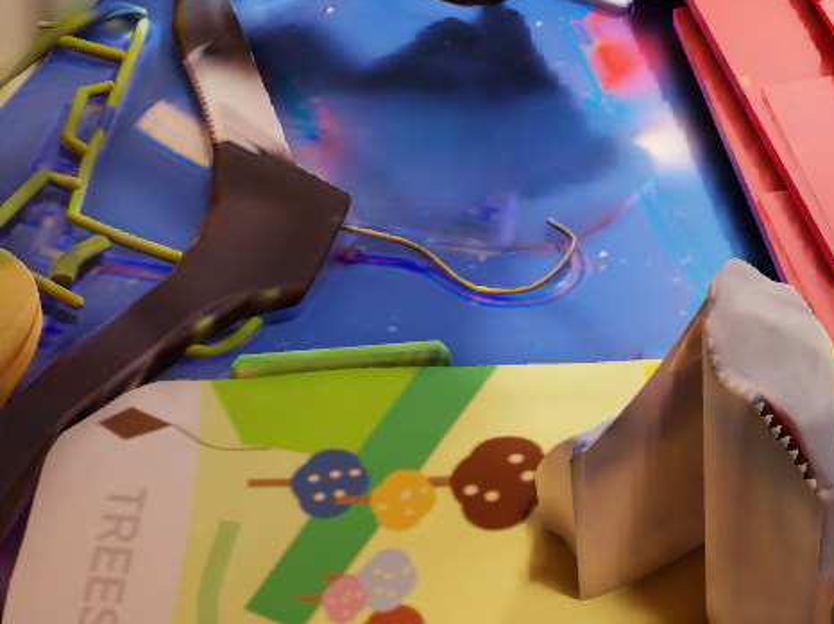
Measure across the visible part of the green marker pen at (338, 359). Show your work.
Physical span: about 8.2 cm
Edge pixels: (231, 366), (448, 352)
Span in pixels = sqrt((448 - 231)^2 + (366 - 352)^2) = 217 px
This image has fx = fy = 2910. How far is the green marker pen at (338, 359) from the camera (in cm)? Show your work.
Distance = focal length * physical span / span in pixels = 2910 * 8.2 / 217 = 110.0 cm
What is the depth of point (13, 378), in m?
1.078
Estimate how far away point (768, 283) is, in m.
0.930
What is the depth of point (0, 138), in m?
1.216
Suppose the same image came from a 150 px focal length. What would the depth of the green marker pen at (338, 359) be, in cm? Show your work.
Distance = focal length * physical span / span in pixels = 150 * 8.2 / 217 = 5.7 cm
